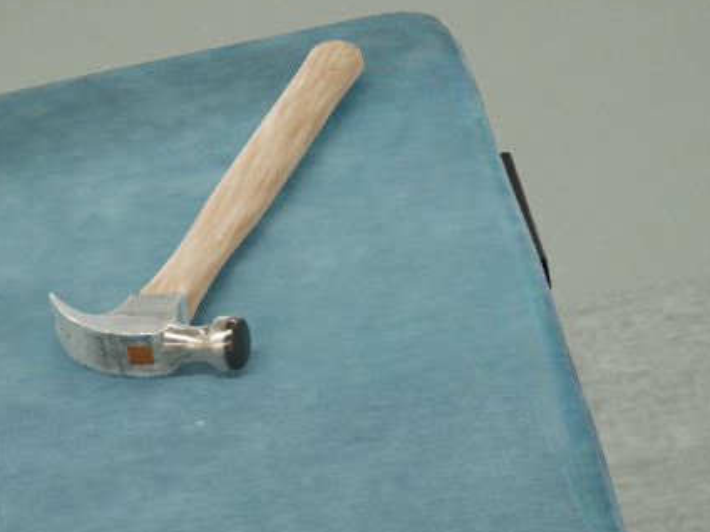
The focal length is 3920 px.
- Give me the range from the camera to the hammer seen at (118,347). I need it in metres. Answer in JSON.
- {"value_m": 1.60}
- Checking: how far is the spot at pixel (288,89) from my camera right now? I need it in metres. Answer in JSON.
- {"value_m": 1.80}
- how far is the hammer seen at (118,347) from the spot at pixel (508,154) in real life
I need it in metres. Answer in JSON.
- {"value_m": 0.29}
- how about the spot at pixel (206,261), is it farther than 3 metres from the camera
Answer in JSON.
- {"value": false}
